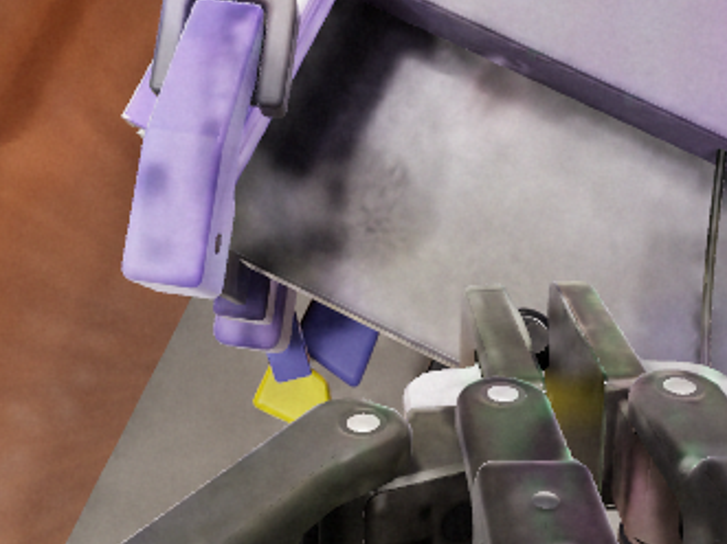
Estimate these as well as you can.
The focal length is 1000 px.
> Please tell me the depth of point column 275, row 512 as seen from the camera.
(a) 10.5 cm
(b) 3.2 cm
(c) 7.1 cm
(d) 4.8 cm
a
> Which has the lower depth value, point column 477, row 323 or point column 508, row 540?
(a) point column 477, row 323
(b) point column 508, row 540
b
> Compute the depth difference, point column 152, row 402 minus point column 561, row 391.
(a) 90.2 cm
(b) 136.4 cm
a
